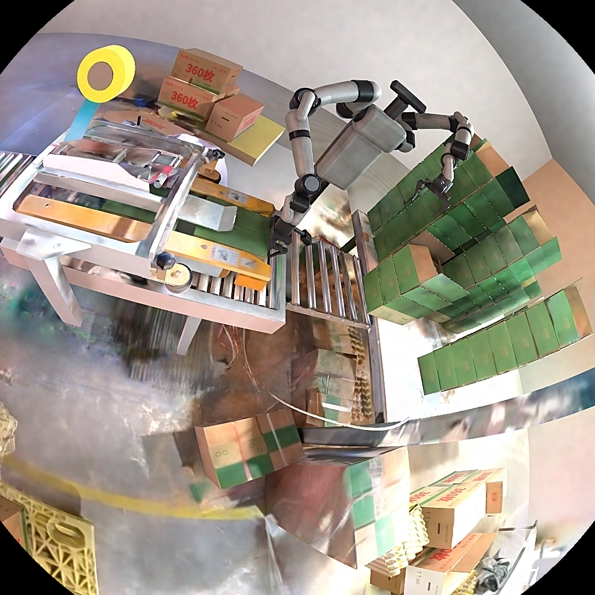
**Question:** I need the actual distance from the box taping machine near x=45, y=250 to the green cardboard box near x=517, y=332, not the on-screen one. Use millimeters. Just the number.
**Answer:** 1422

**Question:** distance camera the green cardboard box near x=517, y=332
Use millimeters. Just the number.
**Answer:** 688

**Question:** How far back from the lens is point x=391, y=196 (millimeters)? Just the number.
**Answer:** 1249

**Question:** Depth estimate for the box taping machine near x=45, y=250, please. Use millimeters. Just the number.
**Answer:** 365

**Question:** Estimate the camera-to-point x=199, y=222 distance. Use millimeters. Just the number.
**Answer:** 694

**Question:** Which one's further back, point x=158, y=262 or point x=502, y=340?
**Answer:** point x=502, y=340

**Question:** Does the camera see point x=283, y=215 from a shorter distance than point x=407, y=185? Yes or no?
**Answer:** Yes

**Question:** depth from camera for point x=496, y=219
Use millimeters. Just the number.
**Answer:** 855

